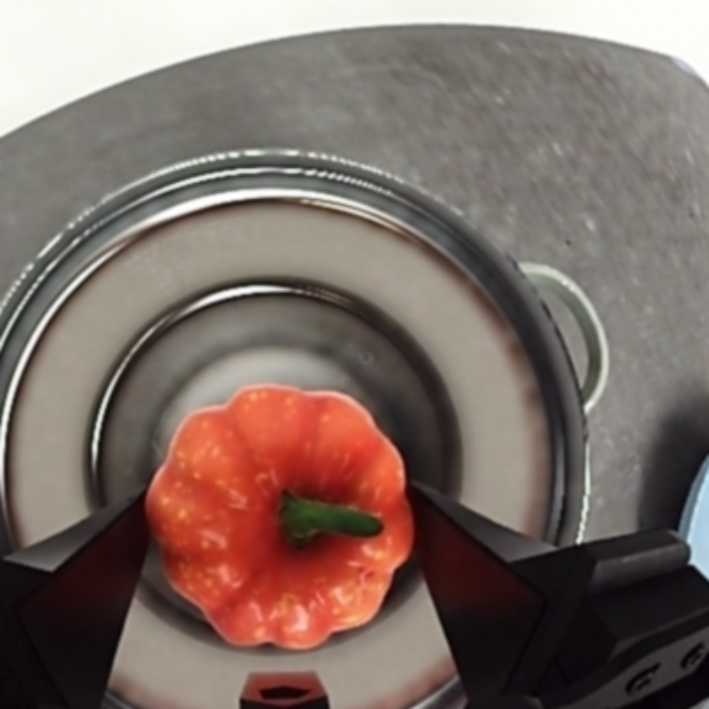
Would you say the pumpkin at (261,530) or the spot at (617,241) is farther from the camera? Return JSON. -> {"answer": "spot at (617,241)"}
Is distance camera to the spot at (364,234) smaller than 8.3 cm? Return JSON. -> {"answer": false}
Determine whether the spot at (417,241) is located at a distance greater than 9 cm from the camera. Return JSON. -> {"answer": true}
